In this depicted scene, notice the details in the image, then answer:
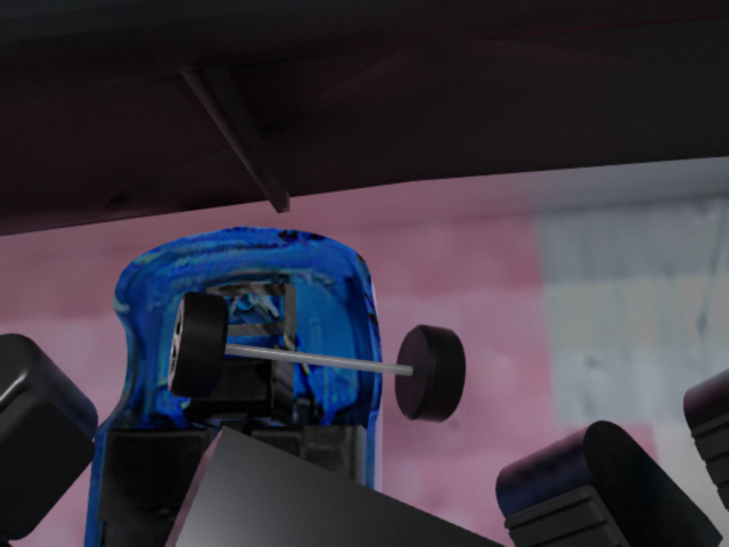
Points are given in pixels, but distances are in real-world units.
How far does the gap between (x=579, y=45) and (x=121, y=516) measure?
0.119 metres

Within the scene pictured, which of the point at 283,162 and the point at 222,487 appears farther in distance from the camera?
the point at 283,162

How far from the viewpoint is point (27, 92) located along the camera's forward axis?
132 mm

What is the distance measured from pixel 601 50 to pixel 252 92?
63 mm

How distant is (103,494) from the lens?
0.457ft

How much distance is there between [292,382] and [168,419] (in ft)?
0.096

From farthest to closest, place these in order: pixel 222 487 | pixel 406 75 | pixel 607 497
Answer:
pixel 406 75
pixel 607 497
pixel 222 487

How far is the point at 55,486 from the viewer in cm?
11.3

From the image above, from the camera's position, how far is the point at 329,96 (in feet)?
0.458

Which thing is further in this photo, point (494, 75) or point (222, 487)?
point (494, 75)

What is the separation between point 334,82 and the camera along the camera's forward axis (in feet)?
0.443

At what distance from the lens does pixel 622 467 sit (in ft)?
0.373

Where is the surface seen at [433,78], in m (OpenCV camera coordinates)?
(0.013, -0.036, 0.136)

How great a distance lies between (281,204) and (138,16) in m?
0.082

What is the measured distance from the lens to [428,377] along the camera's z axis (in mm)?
144

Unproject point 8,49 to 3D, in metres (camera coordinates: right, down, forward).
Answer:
(-0.049, -0.031, 0.101)

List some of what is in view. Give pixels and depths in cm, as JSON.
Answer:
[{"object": "black wheel axle", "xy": [436, 359], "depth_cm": 14.4}]

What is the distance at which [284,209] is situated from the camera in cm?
18.1
